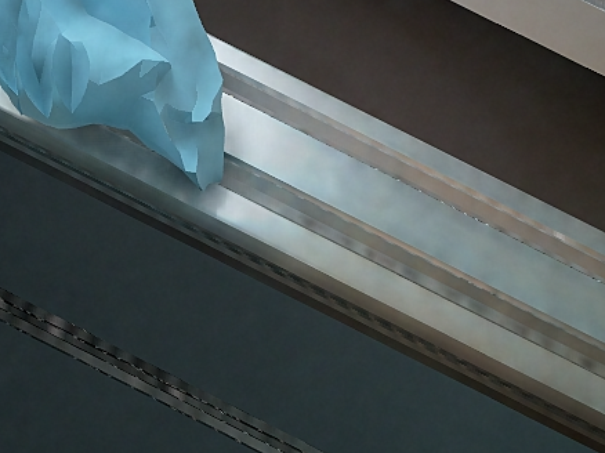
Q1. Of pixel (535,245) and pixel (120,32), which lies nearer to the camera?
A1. Pixel (120,32) is closer to the camera.

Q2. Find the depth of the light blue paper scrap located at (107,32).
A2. About 12.0 cm.

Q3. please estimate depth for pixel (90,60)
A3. 10.9 cm or so.

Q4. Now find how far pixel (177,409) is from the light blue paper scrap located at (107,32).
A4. Estimated: 58.0 cm.

